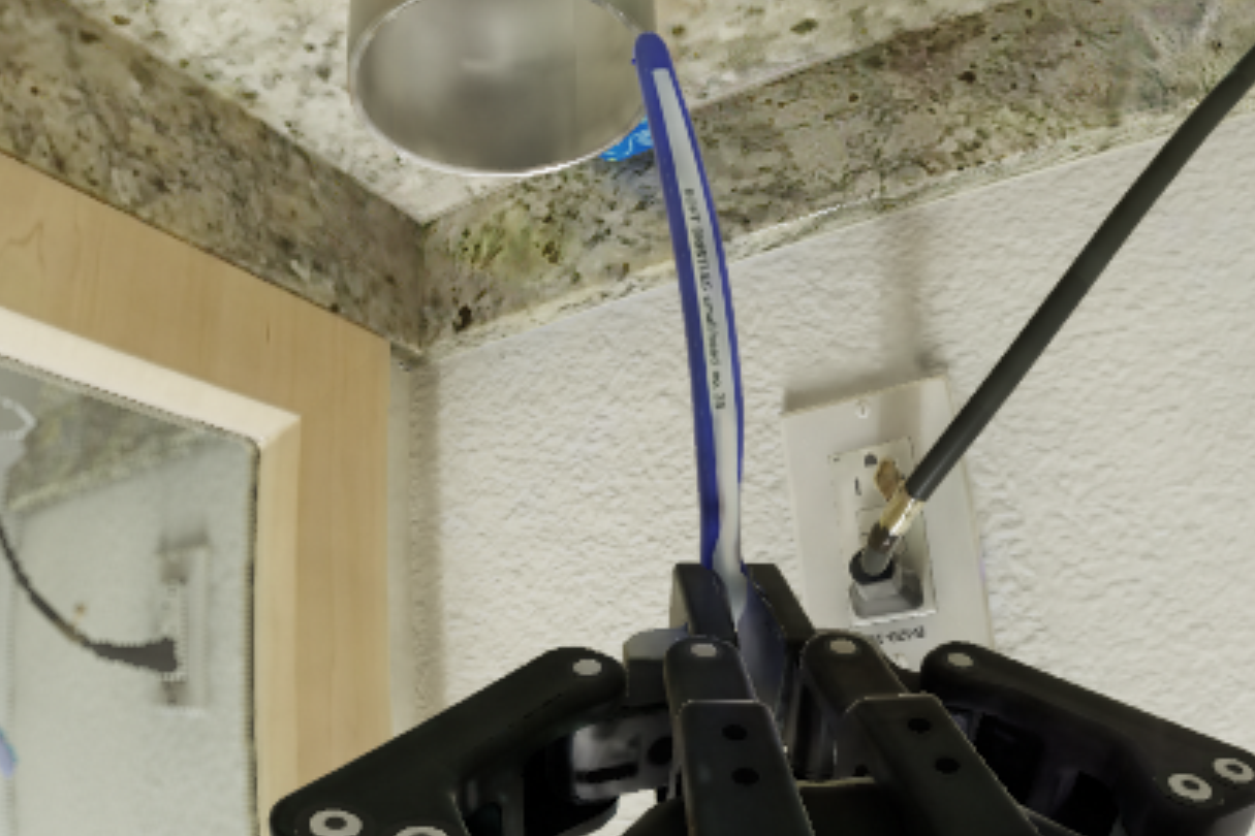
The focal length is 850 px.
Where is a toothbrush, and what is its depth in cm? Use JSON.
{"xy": [711, 360], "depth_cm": 16.1}
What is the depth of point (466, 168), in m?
0.237
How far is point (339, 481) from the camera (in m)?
0.353
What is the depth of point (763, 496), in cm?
33.2
